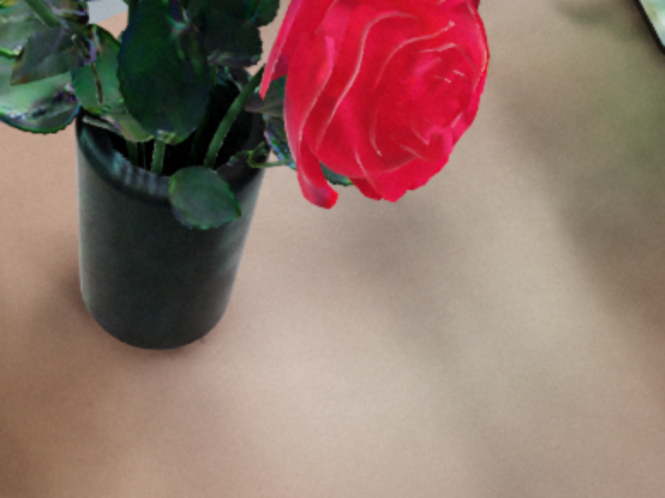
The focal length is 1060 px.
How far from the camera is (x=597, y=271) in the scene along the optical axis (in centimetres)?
73.1

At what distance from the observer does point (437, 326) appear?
0.688m

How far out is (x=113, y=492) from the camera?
0.599 meters

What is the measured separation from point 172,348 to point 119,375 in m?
0.036

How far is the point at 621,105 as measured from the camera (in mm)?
802

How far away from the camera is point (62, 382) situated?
0.621 metres

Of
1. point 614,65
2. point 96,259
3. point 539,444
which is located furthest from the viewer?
point 614,65

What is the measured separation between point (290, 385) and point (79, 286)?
5.68 inches

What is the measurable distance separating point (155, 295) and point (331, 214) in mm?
179

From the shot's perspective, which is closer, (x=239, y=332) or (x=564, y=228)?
(x=239, y=332)

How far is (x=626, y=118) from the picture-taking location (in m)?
0.797

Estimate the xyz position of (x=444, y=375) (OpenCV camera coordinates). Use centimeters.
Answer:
(7.0, 7.9, 67.3)

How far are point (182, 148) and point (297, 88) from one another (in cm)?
23.8

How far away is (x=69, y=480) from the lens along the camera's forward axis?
1.957ft

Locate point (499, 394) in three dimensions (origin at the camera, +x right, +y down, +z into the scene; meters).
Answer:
(0.104, 0.091, 0.674)

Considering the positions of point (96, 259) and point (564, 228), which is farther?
point (564, 228)

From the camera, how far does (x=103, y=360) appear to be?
2.076ft

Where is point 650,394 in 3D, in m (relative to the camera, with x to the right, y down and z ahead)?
(0.202, 0.093, 0.695)

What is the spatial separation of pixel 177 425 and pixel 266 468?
0.190ft

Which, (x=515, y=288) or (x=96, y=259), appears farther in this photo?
(x=515, y=288)

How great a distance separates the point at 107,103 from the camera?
45.1 centimetres

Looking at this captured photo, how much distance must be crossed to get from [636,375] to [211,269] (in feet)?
0.995

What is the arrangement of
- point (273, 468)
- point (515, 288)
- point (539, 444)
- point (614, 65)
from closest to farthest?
point (273, 468), point (539, 444), point (515, 288), point (614, 65)
